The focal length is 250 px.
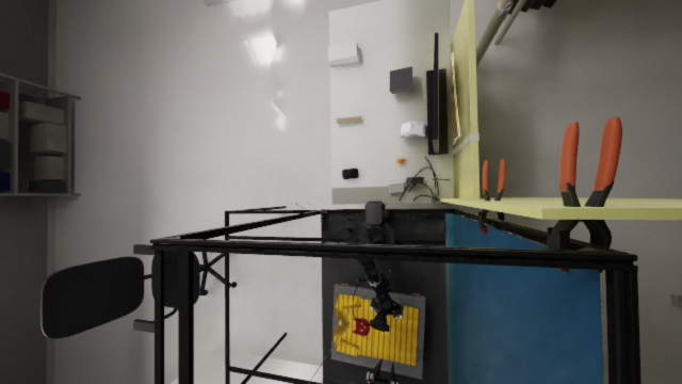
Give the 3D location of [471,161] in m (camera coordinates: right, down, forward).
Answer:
(0.561, -0.131, 1.057)

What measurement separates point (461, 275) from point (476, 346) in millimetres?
285

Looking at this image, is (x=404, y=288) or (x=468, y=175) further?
(x=404, y=288)

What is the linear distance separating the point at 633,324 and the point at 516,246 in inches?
10.41

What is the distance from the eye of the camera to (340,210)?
1427mm

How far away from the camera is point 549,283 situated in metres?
0.43

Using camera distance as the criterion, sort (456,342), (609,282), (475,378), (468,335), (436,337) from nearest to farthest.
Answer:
(609,282)
(475,378)
(468,335)
(456,342)
(436,337)

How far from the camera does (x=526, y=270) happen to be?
0.51 meters

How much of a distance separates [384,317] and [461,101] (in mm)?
1073

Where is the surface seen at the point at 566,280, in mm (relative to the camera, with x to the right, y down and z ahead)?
(353, 138, 385)

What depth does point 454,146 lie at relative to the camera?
140.3 centimetres

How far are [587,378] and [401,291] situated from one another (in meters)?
1.05

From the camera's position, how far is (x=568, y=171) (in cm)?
36.0

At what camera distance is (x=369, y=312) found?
129.3cm

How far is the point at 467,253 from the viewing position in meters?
0.35

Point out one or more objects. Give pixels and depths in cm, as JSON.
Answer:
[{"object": "brown panel", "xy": [457, 132], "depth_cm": 115.7}, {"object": "monitor", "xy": [435, 105], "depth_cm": 100.9}, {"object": "board", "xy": [402, 369], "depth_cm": 125.1}, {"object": "white case", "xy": [342, 51], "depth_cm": 140.7}]

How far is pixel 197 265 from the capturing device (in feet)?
6.73
